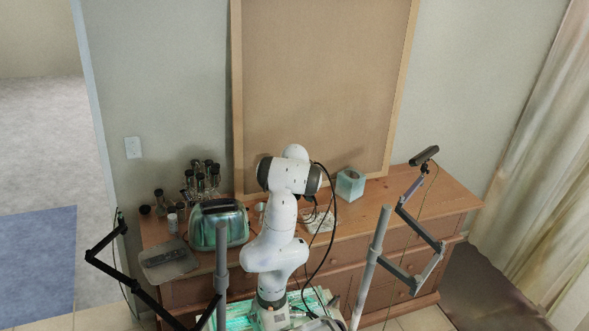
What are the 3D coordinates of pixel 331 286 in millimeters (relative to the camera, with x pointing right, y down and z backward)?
(203, 659, -2266)

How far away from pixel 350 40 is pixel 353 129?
47.2cm

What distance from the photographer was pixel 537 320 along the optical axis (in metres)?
2.729

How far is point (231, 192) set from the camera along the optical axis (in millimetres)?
2196

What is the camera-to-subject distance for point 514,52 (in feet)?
7.997

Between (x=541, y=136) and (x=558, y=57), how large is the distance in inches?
18.75

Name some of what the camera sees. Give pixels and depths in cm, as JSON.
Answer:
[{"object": "light blue tissue box", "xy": [346, 188], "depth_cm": 218.3}, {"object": "wire spice jar carousel", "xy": [205, 193], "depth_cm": 209.3}, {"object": "black remote control", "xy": [169, 255], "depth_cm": 175.1}]

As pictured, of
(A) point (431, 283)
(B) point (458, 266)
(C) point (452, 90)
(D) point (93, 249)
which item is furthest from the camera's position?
(B) point (458, 266)

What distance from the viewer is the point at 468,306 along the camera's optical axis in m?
2.773

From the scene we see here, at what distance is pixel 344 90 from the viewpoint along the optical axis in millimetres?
2047

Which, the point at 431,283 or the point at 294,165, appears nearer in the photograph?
the point at 294,165

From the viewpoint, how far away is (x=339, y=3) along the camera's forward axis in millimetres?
1818

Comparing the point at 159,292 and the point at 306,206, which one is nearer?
the point at 159,292

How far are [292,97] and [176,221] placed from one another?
0.782 m

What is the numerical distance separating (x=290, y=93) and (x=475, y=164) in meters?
1.644

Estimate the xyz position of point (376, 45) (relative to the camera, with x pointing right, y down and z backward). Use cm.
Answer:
(39.1, -57.5, -199.0)

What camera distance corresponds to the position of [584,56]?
229.7cm

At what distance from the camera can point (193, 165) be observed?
1.983 meters
